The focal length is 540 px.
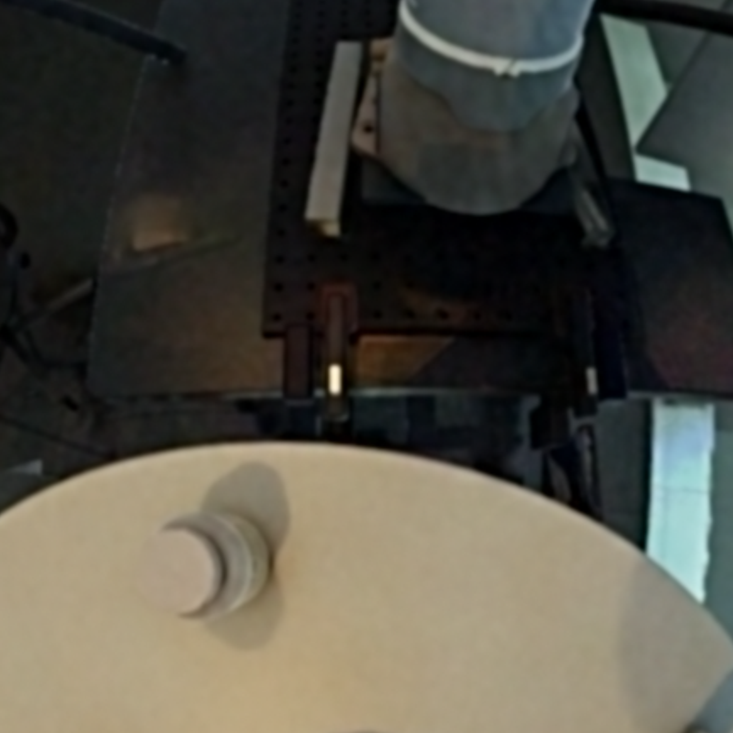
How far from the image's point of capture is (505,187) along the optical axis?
38.0 centimetres

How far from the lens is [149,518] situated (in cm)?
32.0

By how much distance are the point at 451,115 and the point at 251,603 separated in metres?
0.338

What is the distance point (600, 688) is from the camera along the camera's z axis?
0.932ft

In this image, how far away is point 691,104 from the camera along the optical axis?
1.371m

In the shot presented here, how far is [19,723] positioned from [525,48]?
559 mm

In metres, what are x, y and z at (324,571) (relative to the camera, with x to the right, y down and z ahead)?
(-0.026, 0.125, 0.310)

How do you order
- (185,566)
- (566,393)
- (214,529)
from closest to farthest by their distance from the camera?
(185,566) < (214,529) < (566,393)

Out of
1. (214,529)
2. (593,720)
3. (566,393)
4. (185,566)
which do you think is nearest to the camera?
(185,566)

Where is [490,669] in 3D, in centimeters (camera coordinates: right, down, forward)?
(8.0, 18.7, 29.0)

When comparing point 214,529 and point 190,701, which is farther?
point 190,701

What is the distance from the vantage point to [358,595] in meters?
0.306

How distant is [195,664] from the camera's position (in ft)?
0.956

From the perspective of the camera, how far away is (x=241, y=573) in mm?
246

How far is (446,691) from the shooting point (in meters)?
0.286

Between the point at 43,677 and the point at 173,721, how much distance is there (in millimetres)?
107

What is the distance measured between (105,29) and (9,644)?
56.3cm

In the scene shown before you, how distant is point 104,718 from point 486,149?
18.59 inches

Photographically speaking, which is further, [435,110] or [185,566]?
[435,110]

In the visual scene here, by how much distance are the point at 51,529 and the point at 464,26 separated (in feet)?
1.345

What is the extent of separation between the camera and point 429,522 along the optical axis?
31.9 cm

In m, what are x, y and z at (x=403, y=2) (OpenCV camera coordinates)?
(0.025, -0.233, 0.288)
